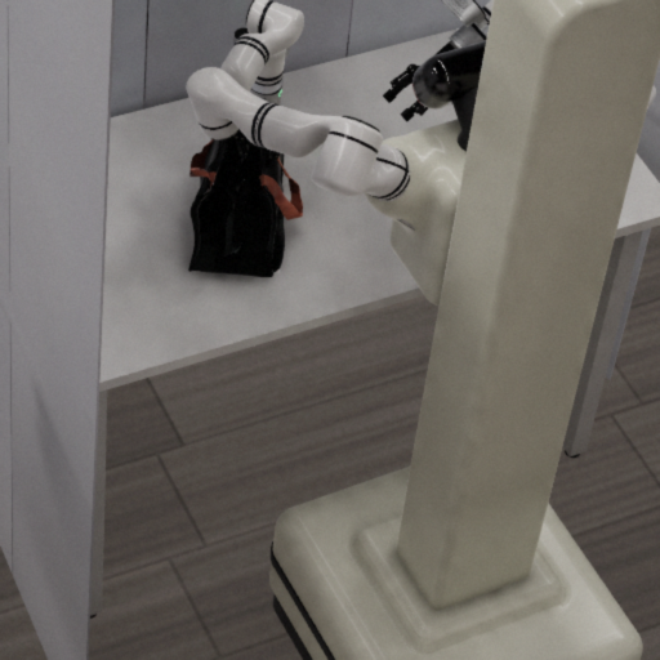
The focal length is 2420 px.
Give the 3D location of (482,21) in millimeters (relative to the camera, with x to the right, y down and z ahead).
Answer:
(264, -534, 4181)

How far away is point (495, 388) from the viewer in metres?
3.813

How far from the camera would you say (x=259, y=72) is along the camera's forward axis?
12.589 ft

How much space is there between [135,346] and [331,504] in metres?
0.566

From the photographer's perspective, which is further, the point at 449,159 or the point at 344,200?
the point at 344,200

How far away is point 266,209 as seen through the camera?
4.118m

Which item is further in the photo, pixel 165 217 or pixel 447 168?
pixel 165 217

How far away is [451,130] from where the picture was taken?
3784 mm

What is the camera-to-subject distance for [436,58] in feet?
12.187

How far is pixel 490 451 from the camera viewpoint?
12.933ft

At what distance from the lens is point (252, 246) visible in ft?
13.640

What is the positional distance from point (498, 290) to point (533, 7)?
0.517 metres

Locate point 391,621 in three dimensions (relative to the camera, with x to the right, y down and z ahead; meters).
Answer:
(0.108, 0.516, 4.267)

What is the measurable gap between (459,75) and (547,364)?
484 mm

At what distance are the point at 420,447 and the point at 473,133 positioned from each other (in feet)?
2.366

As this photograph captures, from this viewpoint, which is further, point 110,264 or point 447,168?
point 110,264

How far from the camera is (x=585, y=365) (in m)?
4.759
